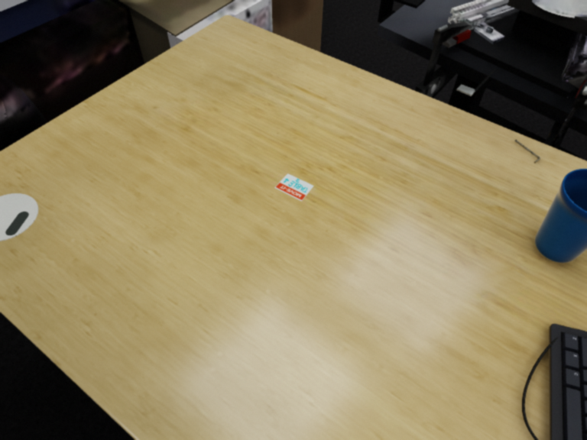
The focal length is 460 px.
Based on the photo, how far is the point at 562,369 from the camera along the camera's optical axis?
54.1 centimetres

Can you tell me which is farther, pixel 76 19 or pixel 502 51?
pixel 76 19

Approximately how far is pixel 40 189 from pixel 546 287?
77.3 centimetres

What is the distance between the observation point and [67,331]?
582 millimetres

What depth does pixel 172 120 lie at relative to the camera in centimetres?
83.8

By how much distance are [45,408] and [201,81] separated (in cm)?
94.1

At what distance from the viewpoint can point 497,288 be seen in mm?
625

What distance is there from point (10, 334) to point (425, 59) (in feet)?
6.648

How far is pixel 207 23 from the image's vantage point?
3.718ft

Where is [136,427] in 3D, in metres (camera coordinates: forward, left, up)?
(0.511, 0.176, -0.233)

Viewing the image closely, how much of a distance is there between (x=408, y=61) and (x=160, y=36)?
4.603ft

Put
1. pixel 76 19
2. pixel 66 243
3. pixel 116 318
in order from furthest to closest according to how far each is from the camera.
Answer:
pixel 76 19, pixel 66 243, pixel 116 318

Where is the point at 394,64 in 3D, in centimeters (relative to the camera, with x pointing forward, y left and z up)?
(217.4, -47.9, 74.1)

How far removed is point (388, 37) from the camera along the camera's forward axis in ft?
3.317

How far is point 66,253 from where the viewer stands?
65.5 centimetres

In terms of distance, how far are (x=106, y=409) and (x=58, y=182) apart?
0.391m

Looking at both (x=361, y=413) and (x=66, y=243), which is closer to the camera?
(x=361, y=413)

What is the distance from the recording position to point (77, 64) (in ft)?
3.753

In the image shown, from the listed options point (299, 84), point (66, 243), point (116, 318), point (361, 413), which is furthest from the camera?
point (299, 84)

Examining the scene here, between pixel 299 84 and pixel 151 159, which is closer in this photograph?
pixel 151 159

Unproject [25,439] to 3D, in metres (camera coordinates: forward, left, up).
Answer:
(1.146, 0.673, -0.552)

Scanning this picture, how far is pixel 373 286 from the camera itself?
62.5cm

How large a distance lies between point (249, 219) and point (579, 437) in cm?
48.7
